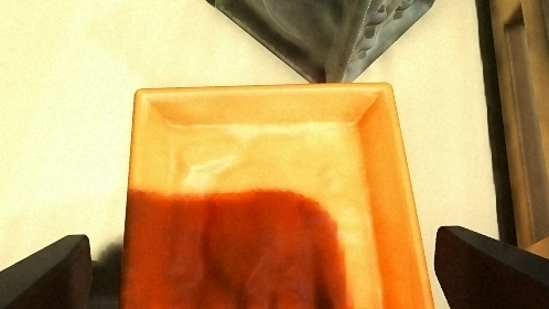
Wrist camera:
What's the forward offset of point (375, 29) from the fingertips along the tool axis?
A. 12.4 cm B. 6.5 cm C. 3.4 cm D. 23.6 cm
B. 6.5 cm
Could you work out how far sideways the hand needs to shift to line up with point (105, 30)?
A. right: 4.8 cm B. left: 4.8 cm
B. left: 4.8 cm
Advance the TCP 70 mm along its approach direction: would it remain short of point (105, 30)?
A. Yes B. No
A. Yes
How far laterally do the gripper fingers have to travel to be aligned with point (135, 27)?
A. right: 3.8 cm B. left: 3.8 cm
B. left: 3.8 cm
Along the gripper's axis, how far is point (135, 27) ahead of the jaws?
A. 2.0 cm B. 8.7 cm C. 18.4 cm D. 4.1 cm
B. 8.7 cm
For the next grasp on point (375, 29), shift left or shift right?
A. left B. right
B. right
